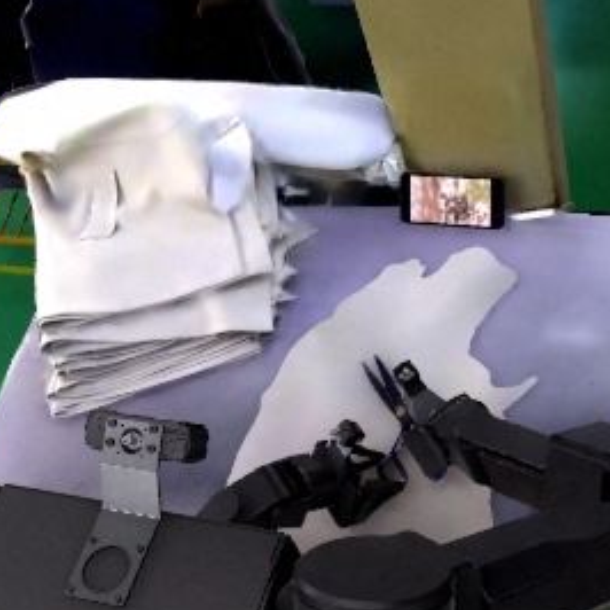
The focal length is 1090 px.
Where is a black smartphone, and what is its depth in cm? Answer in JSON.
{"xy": [425, 200], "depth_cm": 166.9}
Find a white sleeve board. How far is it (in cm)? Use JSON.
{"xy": [122, 108], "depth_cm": 170.6}
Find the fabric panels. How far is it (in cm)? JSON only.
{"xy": [246, 299], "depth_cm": 162.4}
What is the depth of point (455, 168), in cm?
164.6
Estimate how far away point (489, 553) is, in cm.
86.5
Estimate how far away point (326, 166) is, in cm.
164.9
